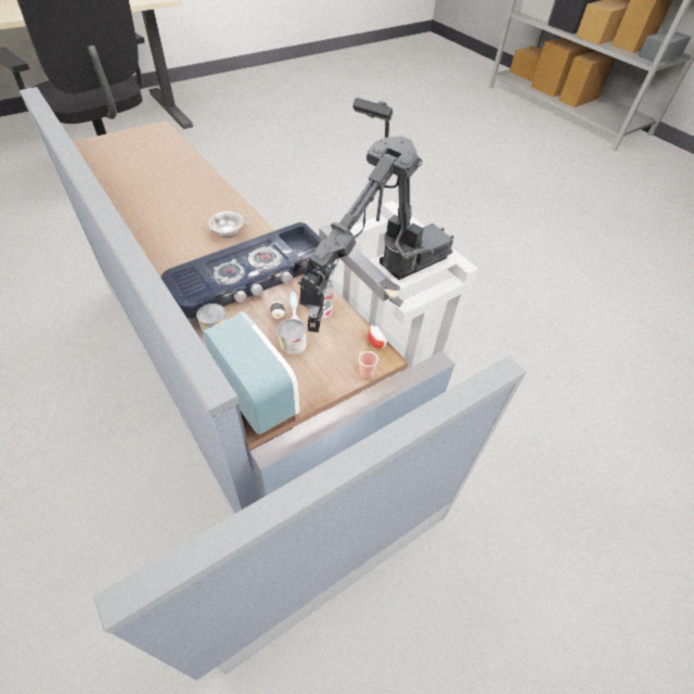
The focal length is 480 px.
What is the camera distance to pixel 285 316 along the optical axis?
46.91 inches

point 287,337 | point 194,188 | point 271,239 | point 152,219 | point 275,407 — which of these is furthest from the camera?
point 194,188

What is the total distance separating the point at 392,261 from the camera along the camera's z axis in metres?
1.26

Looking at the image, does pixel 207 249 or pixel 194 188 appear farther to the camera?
pixel 194 188

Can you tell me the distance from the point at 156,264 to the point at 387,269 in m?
0.63

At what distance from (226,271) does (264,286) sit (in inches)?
4.02

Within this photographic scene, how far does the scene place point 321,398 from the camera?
1038mm

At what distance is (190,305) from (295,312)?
0.25 meters

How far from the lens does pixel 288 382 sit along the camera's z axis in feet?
2.93

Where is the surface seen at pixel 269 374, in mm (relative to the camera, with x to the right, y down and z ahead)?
(-144, 51, 884)

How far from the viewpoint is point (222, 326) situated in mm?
955

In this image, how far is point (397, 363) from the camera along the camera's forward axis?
1110mm

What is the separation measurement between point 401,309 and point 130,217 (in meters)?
0.86

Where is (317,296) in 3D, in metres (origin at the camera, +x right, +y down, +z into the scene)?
(-0.063, -0.106, 1.001)

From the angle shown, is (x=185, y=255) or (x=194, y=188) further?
(x=194, y=188)

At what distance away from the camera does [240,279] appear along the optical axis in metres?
1.21

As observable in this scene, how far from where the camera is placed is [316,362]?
110.1 centimetres
